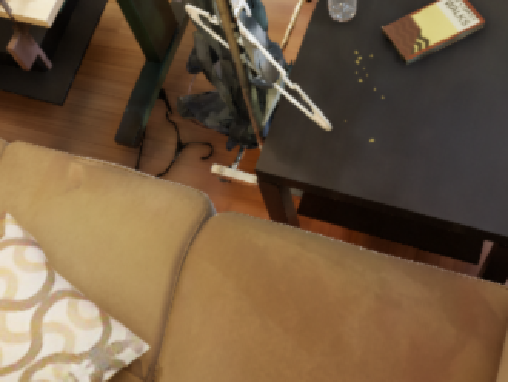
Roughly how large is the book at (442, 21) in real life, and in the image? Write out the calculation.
Actual span ≈ 19.2 cm
Opposite edges: (392, 47), (472, 7)
Span in pixels = √((472 - 392)² + (47 - 7)²) = 89 px
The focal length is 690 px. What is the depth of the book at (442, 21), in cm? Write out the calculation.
Depth = focal length × actual span / span in pixels = 690 × 19.2 / 89 = 148.9 cm
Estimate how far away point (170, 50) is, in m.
2.07
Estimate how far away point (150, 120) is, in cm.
213.8
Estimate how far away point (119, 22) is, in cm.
232.3
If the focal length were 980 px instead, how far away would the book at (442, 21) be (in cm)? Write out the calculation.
Depth = focal length × actual span / span in pixels = 980 × 19.2 / 89 = 211.4 cm
